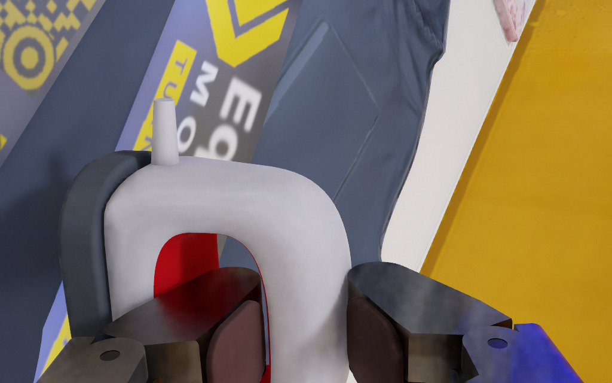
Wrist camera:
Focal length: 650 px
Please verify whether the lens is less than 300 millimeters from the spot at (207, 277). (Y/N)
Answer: Y
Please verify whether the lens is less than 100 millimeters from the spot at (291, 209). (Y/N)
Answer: N
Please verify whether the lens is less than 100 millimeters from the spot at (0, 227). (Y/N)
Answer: N
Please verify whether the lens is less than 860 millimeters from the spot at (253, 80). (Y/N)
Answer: Y
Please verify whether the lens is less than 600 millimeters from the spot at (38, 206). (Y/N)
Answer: Y
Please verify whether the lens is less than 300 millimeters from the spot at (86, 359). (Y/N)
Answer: Y
